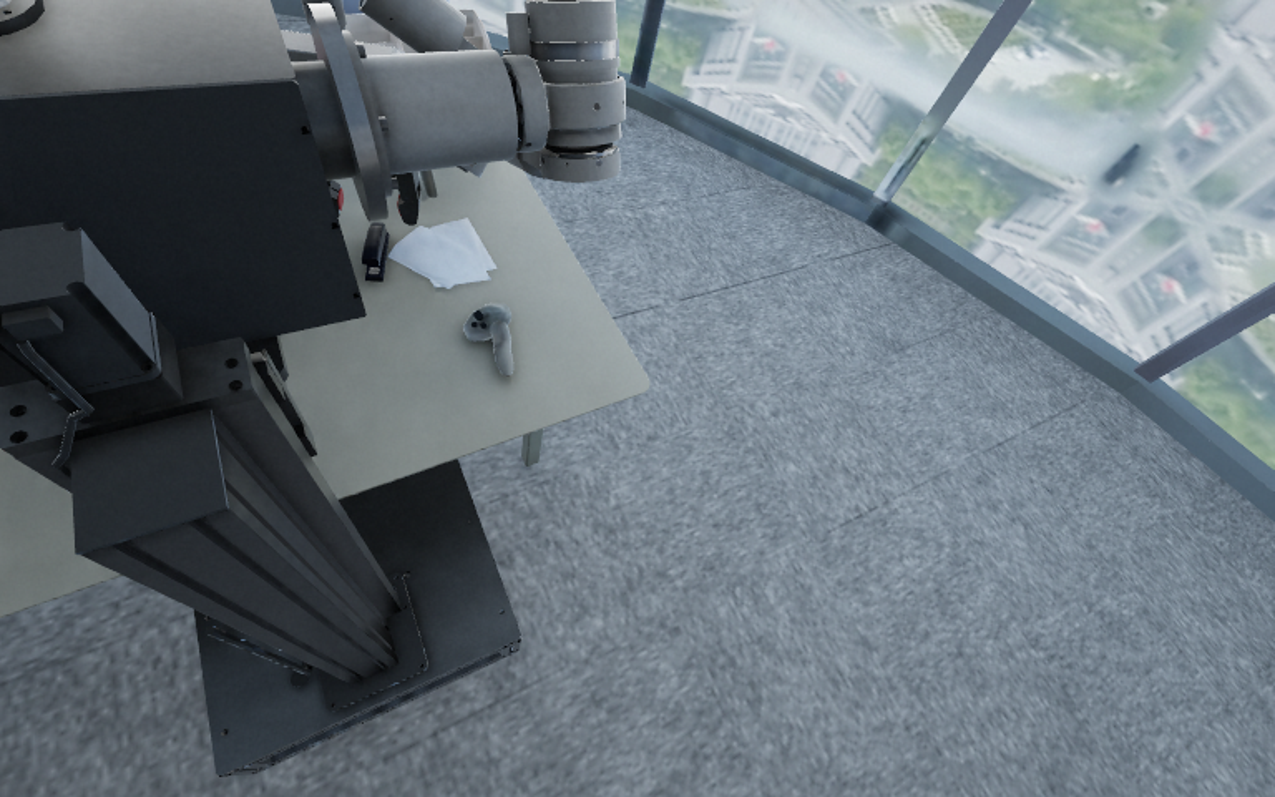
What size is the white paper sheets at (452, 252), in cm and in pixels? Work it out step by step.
Actual size ≈ 16.1 cm
Endpoints: (402, 263), (484, 246)
Size in pixels = √((484 − 402)² + (263 − 246)²) = 84 px
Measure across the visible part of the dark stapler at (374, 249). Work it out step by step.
Actual size ≈ 11.6 cm
Endpoints: (370, 280), (379, 222)
Size in pixels = √((379 − 370)² + (280 − 222)²) = 59 px
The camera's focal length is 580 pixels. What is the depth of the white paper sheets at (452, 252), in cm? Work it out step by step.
Depth = focal length × actual size / size in pixels = 580 × 16.1 / 84 = 111.2 cm
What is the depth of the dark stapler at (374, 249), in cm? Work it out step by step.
Depth = focal length × actual size / size in pixels = 580 × 11.6 / 59 = 114.0 cm
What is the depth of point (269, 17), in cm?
39.8
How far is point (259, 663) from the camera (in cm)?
102.0
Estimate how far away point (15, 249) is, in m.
0.311
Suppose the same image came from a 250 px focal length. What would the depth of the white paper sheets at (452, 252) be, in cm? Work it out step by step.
Depth = focal length × actual size / size in pixels = 250 × 16.1 / 84 = 47.9 cm
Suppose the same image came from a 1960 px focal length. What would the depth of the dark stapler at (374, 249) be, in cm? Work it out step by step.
Depth = focal length × actual size / size in pixels = 1960 × 11.6 / 59 = 385.4 cm
